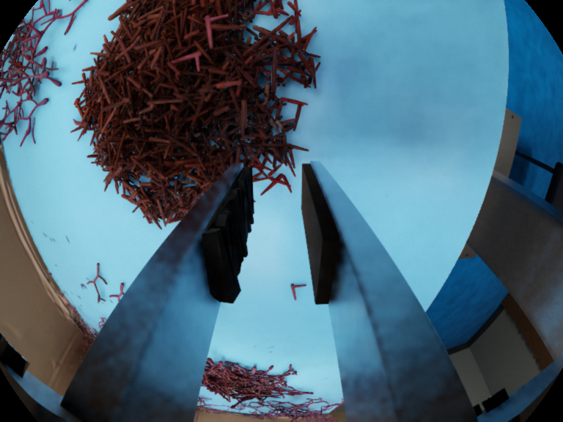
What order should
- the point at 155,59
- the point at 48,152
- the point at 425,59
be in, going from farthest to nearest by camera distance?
the point at 48,152, the point at 425,59, the point at 155,59

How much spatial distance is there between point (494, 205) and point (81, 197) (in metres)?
0.567

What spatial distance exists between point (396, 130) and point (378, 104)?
0.019 m

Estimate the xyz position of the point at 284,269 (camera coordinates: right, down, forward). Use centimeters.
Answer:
(0.2, 4.4, 16.3)

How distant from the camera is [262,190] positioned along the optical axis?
0.133 metres

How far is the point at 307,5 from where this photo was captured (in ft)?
0.267

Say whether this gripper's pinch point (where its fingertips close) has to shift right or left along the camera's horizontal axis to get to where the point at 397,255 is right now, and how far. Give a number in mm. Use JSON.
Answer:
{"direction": "right", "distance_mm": 94}

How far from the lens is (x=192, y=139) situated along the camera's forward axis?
4.44 inches

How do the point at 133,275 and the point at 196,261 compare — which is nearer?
the point at 196,261

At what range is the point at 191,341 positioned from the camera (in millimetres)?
29

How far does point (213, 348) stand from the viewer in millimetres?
230

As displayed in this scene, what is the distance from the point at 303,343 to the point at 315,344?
0.015 meters

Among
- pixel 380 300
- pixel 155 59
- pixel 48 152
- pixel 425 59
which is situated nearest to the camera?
pixel 380 300

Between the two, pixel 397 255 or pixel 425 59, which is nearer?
pixel 425 59

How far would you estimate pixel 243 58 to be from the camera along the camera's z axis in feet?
0.286

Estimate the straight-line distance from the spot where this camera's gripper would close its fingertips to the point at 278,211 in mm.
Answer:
56

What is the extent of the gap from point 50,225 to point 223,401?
517 mm

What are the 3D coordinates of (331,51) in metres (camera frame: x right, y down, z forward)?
(0.027, -0.084, 0.094)

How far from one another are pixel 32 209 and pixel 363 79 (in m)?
0.344

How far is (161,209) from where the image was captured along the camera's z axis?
0.128m

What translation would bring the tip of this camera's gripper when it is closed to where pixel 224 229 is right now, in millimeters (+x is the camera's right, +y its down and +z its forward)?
(-10, 13, -41)

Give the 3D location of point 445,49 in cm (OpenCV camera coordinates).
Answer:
(10.2, -10.1, 8.5)

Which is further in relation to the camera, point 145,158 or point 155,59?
point 145,158

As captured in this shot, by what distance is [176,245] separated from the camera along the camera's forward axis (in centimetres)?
3.4

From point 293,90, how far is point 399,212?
0.344ft

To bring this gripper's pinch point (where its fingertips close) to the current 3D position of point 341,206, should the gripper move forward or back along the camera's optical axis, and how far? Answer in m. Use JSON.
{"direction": "back", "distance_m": 0.038}

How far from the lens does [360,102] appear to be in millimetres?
107
